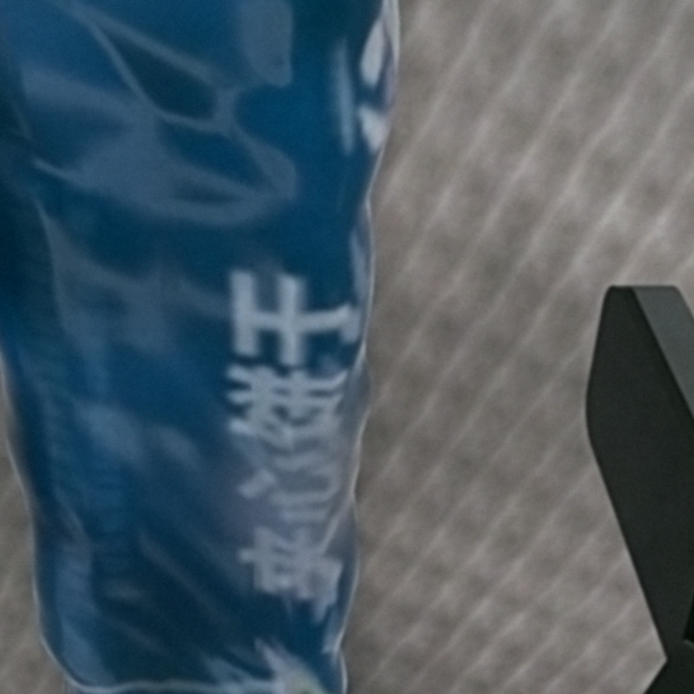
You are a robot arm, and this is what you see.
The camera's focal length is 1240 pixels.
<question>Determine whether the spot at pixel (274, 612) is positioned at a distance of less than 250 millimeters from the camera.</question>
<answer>Yes</answer>
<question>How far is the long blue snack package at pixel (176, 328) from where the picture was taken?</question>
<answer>13.8 centimeters</answer>
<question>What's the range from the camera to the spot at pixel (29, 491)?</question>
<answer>15.7 centimeters</answer>
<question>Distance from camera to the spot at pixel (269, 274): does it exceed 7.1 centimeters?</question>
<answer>Yes</answer>
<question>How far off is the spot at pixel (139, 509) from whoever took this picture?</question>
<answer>15.5 centimeters</answer>
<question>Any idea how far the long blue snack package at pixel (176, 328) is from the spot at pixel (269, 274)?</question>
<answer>1.3 centimeters</answer>
